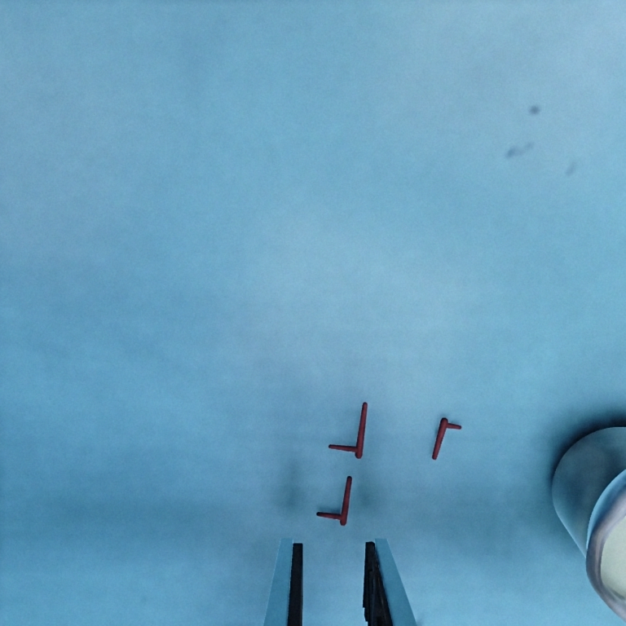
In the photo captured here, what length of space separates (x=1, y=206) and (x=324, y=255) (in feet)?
0.355

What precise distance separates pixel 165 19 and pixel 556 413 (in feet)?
0.600

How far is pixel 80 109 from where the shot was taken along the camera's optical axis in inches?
5.52

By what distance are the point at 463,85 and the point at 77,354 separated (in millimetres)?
156

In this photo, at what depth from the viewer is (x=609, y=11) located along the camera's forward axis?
0.136 metres

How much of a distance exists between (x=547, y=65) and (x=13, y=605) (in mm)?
264

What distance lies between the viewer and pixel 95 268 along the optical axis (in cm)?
14.6

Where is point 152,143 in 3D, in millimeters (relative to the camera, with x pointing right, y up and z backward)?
(-52, 55, -141)

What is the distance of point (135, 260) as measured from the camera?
0.146 meters

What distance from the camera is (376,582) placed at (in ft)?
0.377

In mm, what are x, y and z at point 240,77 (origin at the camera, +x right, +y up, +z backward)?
(-23, 75, -139)

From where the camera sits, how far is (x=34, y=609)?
0.532 ft

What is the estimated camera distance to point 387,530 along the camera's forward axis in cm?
15.7

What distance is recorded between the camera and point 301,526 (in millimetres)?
158

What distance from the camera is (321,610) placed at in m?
0.162

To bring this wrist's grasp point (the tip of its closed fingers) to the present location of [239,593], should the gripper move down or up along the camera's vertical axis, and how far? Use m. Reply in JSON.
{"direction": "down", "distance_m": 0.025}

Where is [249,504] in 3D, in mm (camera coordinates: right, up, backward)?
(-23, -69, -157)

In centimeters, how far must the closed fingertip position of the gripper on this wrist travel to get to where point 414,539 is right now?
3.9

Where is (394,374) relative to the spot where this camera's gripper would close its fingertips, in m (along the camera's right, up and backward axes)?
(0.022, 0.058, -0.017)

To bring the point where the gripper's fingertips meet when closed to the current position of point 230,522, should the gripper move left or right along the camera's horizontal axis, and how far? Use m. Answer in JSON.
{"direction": "left", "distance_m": 0.036}

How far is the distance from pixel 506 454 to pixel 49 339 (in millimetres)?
164

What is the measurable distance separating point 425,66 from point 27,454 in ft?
0.619
